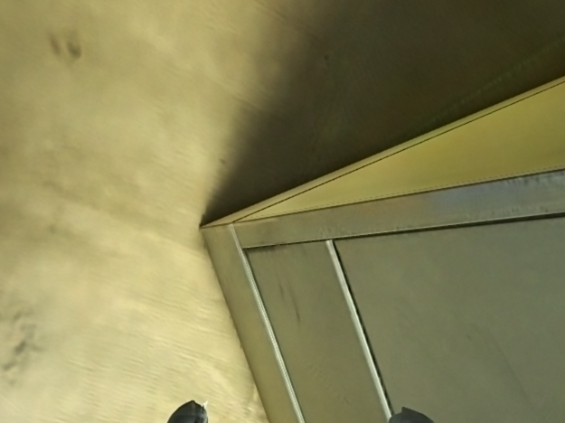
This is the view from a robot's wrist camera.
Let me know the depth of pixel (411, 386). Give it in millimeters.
Around 393 mm.

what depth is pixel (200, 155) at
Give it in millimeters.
It's roughly 511 mm from the lens.

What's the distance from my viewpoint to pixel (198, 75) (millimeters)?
Somewhere near 516 mm.

